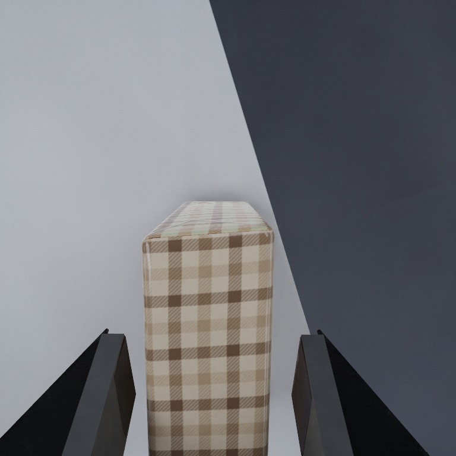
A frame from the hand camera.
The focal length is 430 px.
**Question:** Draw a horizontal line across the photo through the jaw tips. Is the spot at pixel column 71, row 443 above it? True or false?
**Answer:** false

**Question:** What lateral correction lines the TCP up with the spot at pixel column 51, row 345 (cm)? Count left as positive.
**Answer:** 8.2

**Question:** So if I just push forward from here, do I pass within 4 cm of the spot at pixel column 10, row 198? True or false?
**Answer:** false

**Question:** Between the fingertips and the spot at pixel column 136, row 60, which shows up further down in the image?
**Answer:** the fingertips

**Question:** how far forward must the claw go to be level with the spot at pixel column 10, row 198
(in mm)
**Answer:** 91

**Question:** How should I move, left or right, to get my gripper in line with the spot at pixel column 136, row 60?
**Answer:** left

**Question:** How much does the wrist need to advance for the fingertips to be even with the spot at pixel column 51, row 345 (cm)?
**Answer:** 6.0

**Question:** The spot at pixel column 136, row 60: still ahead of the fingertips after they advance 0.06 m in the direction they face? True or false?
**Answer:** true

